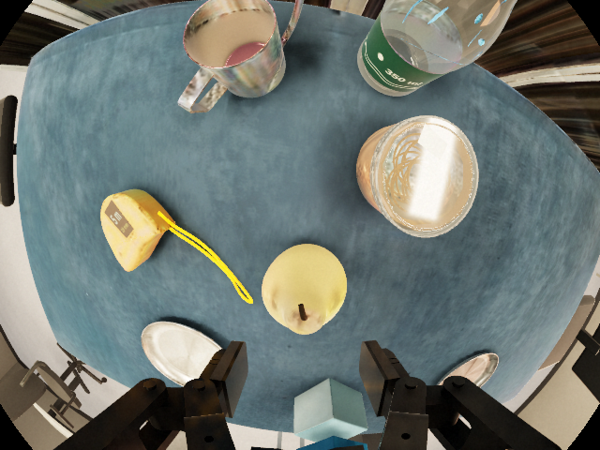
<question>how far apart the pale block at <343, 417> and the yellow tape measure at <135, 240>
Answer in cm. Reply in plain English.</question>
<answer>As the crow flies, the pale block at <343, 417> to the yellow tape measure at <135, 240> is 29.7 cm.</answer>
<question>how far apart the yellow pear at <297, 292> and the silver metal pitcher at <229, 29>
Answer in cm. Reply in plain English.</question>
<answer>As the crow flies, the yellow pear at <297, 292> to the silver metal pitcher at <229, 29> is 19.7 cm.</answer>
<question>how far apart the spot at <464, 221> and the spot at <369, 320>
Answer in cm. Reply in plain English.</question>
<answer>As the crow flies, the spot at <464, 221> to the spot at <369, 320> is 14.7 cm.</answer>
